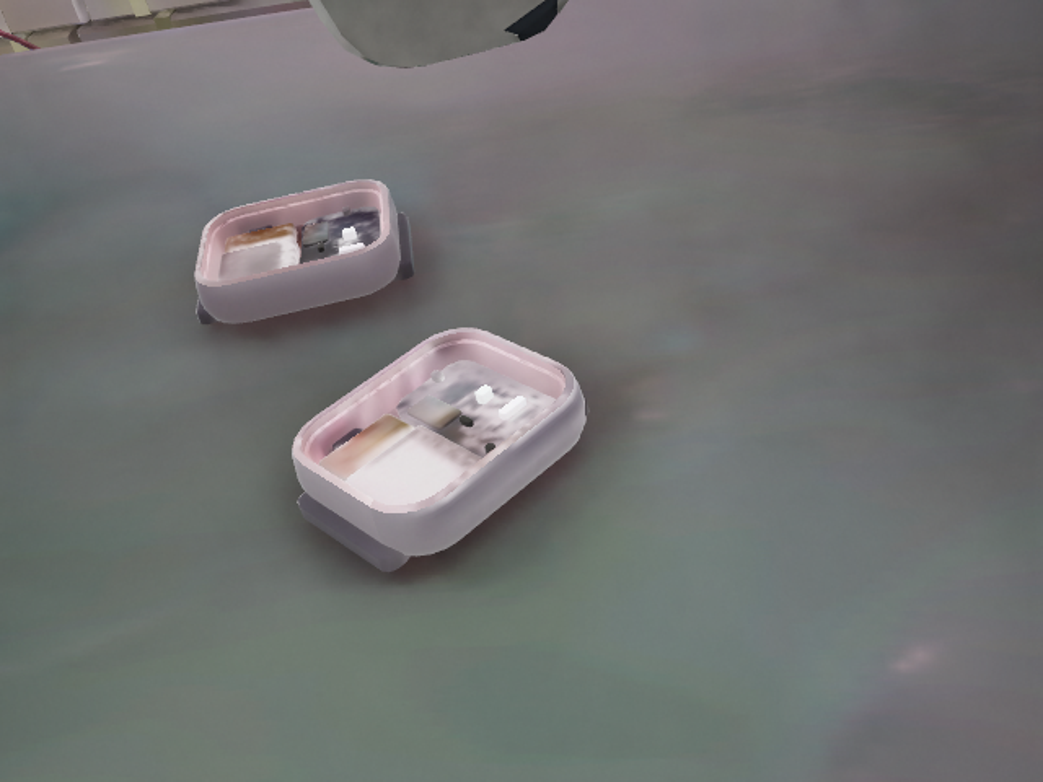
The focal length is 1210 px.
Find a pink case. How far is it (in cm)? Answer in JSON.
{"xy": [294, 254], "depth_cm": 27.2}
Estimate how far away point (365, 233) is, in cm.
27.7
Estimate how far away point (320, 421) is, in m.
0.21
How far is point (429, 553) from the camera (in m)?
0.20
